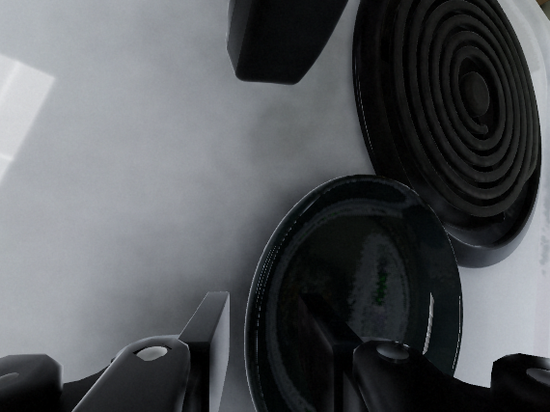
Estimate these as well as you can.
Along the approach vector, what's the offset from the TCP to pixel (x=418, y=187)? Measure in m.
Pixel (x=418, y=187): 0.127 meters.
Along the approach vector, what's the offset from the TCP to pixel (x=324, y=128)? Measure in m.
Pixel (x=324, y=128): 0.048 meters.
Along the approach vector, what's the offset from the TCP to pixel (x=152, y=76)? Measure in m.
Pixel (x=152, y=76): 0.011 meters.
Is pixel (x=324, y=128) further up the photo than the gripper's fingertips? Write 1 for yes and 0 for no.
1.
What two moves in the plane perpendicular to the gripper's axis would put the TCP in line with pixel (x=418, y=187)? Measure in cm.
You'd move 13.6 centimeters right and 6.0 centimeters up.
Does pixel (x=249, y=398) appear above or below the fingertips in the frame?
Pixel (x=249, y=398) appears below the fingertips in the frame.
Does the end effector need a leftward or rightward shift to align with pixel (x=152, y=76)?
Looks like left.
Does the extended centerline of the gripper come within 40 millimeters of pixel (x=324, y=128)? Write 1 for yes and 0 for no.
0
